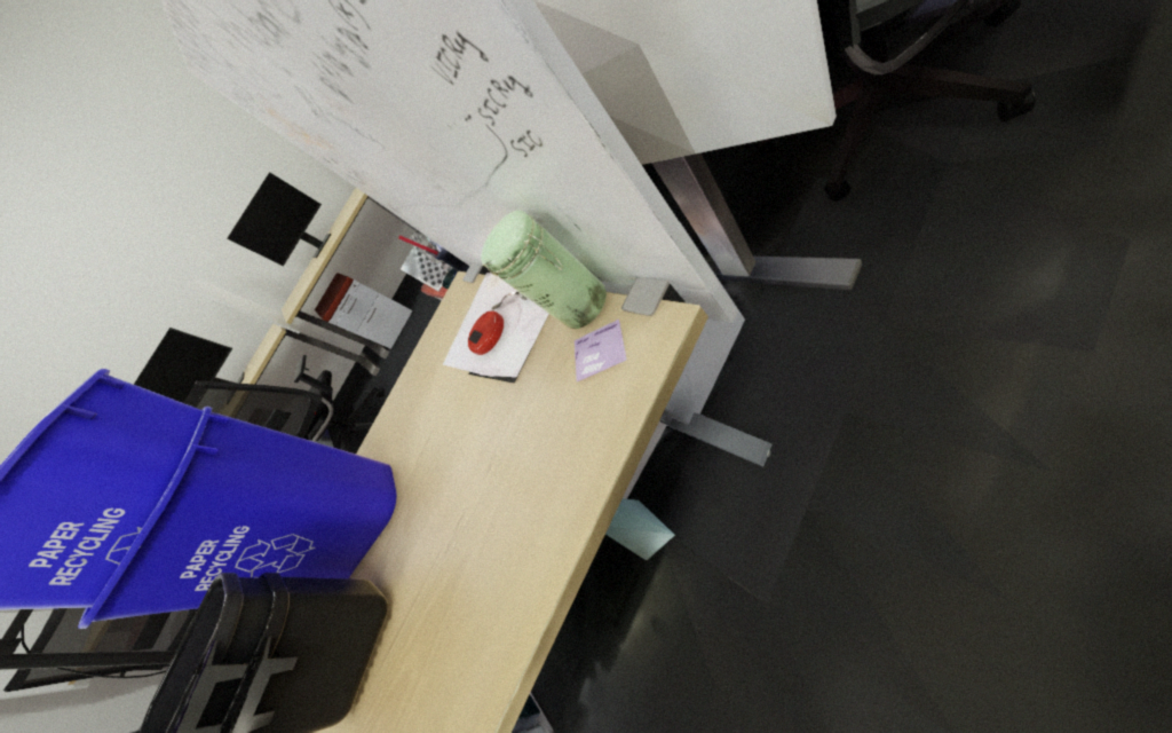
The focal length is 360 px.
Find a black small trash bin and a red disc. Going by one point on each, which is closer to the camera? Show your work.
Black small trash bin: pixel (223, 659), depth ≈ 42.6 cm
Red disc: pixel (477, 337), depth ≈ 70.5 cm
Comparison: 42.6 < 70.5
Answer: black small trash bin
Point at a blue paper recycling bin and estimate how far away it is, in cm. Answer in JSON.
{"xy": [338, 509], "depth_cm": 61.2}
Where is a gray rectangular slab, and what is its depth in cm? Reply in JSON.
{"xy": [651, 297], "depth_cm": 48.4}
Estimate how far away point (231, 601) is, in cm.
44.0
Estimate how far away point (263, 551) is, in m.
0.568
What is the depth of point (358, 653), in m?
0.534
